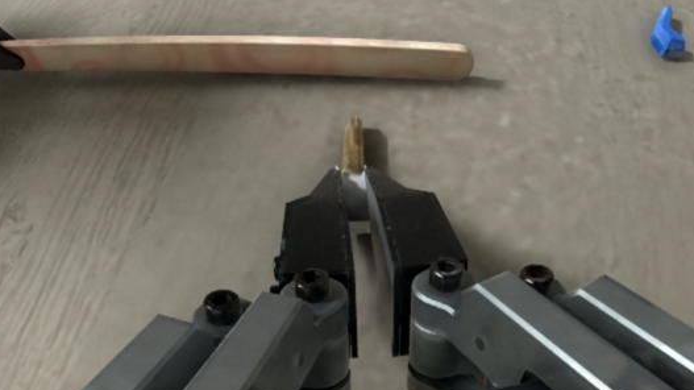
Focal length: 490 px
What is the distance that the fingertips are from the flat stick?
A: 24.3 centimetres
B: 11.5 centimetres
C: 5.5 centimetres
D: 51.2 centimetres
Answer:
C
